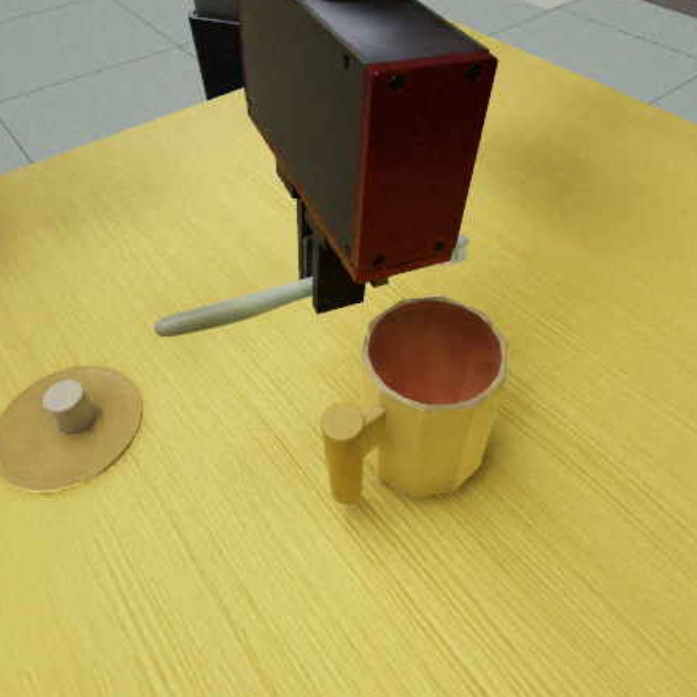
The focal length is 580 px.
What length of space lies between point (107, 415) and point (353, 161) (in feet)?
0.98

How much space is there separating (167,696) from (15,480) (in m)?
0.17

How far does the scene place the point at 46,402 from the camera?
1.273 feet

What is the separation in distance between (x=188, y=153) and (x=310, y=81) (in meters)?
0.46

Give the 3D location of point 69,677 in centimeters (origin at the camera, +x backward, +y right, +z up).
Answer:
(-31.6, -14.5, -17.0)

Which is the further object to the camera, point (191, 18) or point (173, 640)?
point (191, 18)

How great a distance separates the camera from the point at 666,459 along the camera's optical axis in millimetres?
381

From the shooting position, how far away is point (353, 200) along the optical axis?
20.1 cm

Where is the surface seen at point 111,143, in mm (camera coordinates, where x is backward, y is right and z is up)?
(-638, -264, 230)

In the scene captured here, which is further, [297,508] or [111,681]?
[297,508]

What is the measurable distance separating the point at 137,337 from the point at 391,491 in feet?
0.77

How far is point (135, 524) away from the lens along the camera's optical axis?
36.5 centimetres

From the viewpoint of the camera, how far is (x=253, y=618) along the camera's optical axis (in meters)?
0.33

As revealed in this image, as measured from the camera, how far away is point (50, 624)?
1.089 feet

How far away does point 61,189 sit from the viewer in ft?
1.92

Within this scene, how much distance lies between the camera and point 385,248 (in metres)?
0.21

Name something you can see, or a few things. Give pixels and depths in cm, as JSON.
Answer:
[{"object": "beige cup", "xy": [432, 391], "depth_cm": 40.3}, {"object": "round brown coaster", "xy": [46, 461], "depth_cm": 39.1}, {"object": "light green toothbrush", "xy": [251, 305], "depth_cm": 30.6}]

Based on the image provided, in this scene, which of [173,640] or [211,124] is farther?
[211,124]
